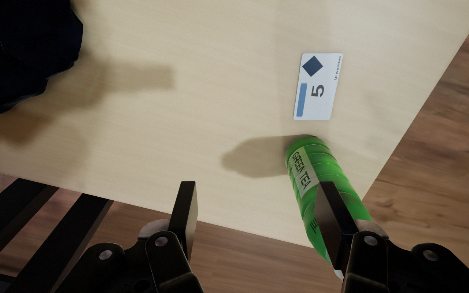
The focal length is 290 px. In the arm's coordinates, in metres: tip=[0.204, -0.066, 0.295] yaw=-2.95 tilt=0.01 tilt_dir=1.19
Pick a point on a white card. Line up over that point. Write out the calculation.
White card: at (321, 86)
Going straight down, the gripper lands at: (244, 79)
Error right in the image ≈ 0.096 m
Error up in the image ≈ -0.007 m
Image right, in the arm's axes = (cos(yaw), sin(yaw)) = (cos(-2.95), sin(-2.95)) = (-0.982, -0.190)
Image up, in the arm's axes = (-sin(yaw), cos(yaw)) = (0.190, -0.982)
Move = error right × image right + error up × image up = 0.096 × (-0.982, -0.190) + (-0.007) × (0.190, -0.982) = (-0.096, -0.011) m
New position = tip + move = (0.204, -0.066) + (-0.096, -0.011) = (0.108, -0.077) m
Length of the move = √((-0.096)² + (-0.011)²) = 0.097 m
Already lined up (within 0.02 m)? 0.097 ≥ 0.02, so no
